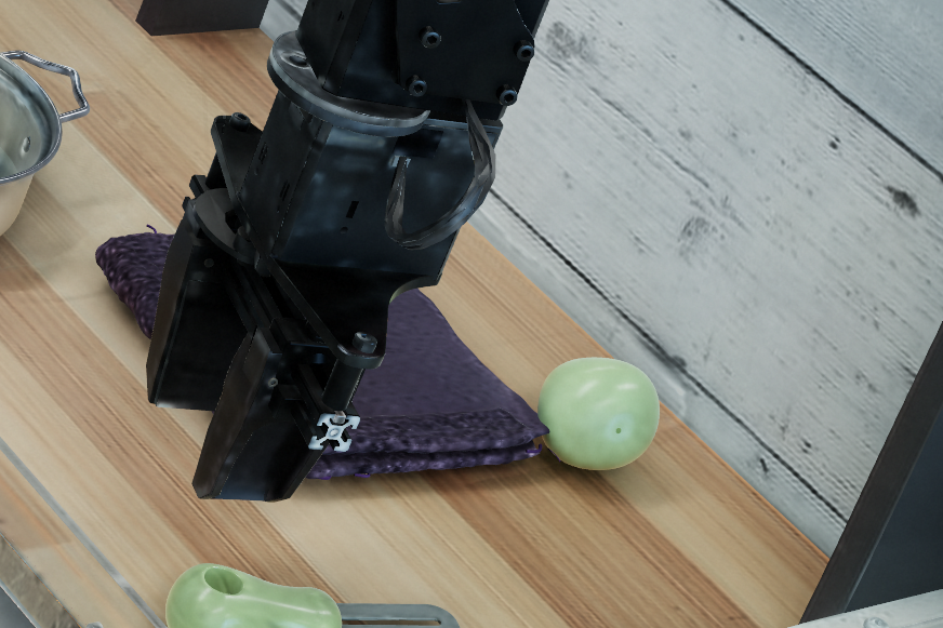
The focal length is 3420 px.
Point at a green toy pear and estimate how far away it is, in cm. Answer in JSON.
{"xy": [618, 400], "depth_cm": 96.0}
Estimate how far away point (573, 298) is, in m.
1.052
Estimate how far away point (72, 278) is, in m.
0.979
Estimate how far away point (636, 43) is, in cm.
102.1
